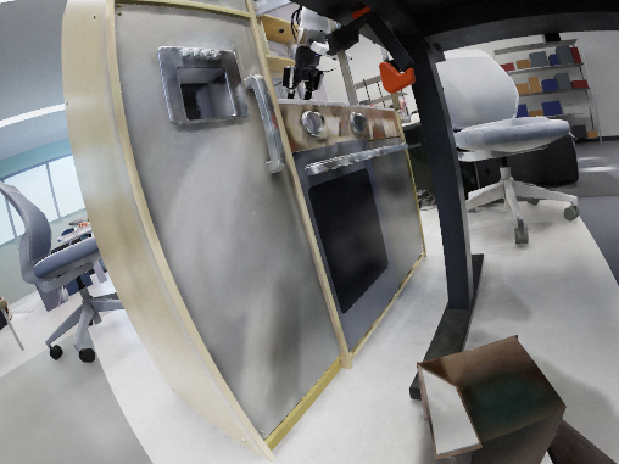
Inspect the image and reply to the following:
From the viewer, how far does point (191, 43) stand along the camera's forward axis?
0.335m

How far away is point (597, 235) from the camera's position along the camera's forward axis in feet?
2.204

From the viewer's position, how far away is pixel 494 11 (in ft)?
1.140

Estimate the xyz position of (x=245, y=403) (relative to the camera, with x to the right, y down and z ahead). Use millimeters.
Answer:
(-99, 252, 368)

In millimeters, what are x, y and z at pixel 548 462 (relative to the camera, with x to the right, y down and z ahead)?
(321, 316, 201)

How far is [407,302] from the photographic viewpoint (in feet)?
2.515

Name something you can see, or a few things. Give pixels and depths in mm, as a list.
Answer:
- carton (496,411): 225 mm
- oven door (364,240): 665 mm
- chair (478,112): 1149 mm
- fridge door (226,180): 385 mm

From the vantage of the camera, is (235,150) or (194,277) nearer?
(194,277)

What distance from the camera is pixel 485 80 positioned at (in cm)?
110.1

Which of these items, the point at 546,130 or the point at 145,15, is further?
the point at 546,130

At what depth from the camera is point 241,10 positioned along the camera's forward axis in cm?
40.5

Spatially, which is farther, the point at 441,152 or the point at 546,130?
the point at 546,130

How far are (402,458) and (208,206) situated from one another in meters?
0.461

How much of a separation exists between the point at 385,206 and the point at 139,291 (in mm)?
640

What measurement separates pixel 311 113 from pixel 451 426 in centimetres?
53.9

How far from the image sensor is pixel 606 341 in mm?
319

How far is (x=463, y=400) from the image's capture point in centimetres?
25.9

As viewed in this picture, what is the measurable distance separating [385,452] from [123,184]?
52.3 cm
